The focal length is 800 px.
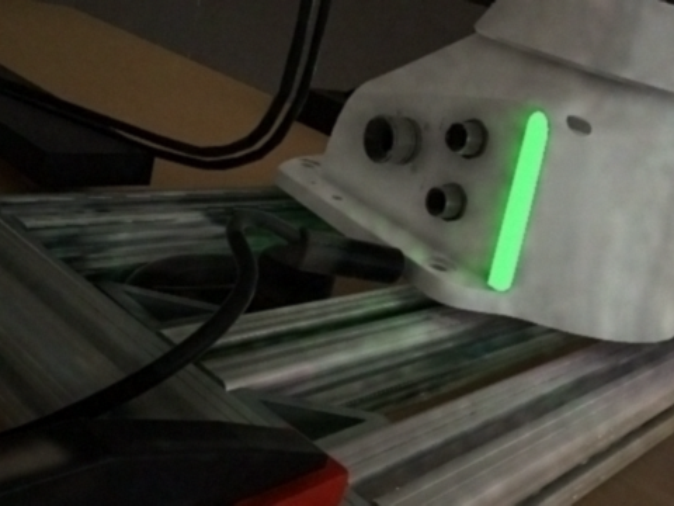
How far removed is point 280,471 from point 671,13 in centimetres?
23.7

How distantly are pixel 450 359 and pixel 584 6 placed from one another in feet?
0.528

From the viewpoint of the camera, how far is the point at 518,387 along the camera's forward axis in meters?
0.291

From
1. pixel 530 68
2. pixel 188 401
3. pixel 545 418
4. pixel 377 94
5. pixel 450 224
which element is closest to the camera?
pixel 188 401

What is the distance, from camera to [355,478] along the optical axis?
21.6 centimetres

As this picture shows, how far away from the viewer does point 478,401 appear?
273mm

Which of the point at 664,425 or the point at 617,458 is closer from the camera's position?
the point at 617,458

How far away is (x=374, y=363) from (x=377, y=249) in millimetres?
57

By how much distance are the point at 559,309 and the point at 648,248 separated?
47mm

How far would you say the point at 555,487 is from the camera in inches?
10.94

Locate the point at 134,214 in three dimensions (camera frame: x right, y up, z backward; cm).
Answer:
(-9.0, 1.7, -36.0)

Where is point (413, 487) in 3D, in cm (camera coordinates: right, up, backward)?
(2.1, -6.3, -21.8)

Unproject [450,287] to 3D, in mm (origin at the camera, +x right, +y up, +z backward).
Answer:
(47, -14, -332)

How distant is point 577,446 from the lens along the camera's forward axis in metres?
0.269

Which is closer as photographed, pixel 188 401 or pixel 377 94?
pixel 188 401

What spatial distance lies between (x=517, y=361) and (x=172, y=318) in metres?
0.183

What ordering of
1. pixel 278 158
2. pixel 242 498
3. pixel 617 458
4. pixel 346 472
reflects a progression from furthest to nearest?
pixel 278 158 → pixel 617 458 → pixel 346 472 → pixel 242 498

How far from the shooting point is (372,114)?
1.322ft

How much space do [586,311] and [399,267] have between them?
0.081m

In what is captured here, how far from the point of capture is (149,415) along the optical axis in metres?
0.220

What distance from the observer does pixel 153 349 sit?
0.831 feet

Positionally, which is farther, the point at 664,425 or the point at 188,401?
the point at 664,425

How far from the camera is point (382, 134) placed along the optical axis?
385 mm
